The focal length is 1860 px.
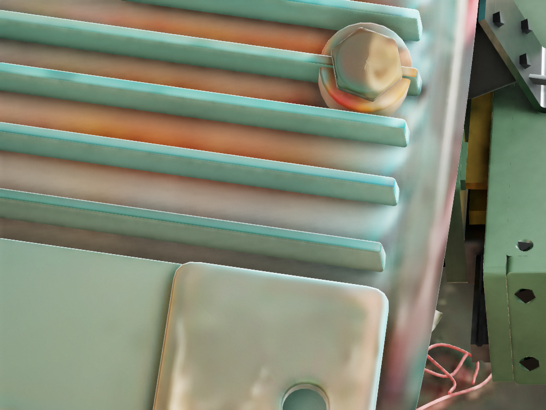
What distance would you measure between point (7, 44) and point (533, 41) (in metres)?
0.154

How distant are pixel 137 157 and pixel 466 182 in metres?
0.099

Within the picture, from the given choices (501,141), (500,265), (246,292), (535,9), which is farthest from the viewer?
(535,9)

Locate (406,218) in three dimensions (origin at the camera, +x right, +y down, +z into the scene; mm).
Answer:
(34, 3, 470)

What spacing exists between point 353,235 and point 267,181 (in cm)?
2.6

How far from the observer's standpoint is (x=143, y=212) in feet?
1.502

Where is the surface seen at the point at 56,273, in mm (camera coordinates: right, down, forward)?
(-53, 17, 454)

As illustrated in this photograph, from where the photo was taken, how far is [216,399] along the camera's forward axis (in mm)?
444

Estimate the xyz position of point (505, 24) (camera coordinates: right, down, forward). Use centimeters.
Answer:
(6.4, -5.0, 51.5)

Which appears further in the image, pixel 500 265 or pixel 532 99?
pixel 532 99

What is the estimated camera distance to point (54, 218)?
18.51 inches

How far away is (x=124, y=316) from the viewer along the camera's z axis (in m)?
0.451

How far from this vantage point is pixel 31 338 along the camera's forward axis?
17.73 inches

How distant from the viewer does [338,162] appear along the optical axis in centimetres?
47.0

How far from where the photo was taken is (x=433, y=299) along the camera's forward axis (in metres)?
0.476

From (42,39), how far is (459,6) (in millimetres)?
107

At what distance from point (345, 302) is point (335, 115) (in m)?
0.046

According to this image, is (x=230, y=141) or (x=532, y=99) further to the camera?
(x=532, y=99)

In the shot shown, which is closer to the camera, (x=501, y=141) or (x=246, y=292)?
(x=246, y=292)

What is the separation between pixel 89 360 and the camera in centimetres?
44.9

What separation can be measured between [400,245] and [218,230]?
0.156 ft

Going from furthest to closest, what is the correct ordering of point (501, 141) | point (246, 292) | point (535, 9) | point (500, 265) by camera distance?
point (535, 9) > point (501, 141) > point (500, 265) > point (246, 292)

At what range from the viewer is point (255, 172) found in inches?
18.13
